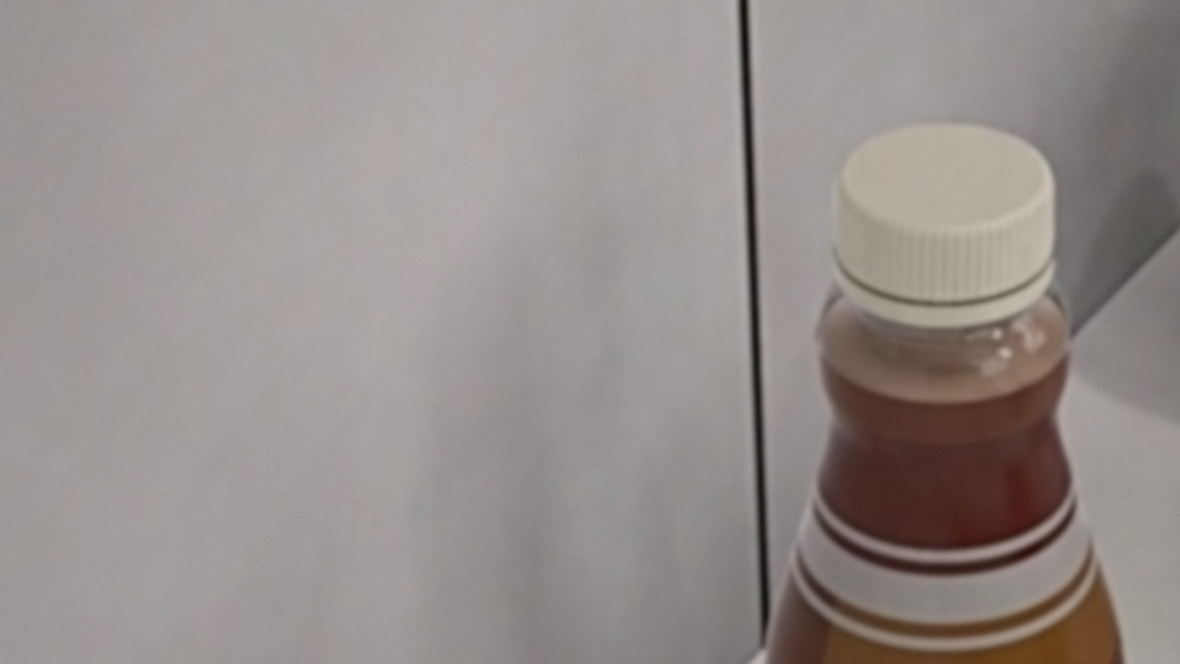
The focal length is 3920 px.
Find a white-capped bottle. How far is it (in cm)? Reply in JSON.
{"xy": [992, 240], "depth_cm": 55.1}
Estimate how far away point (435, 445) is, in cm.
62.2
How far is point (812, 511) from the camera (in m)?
0.592
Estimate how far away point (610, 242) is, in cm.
65.1
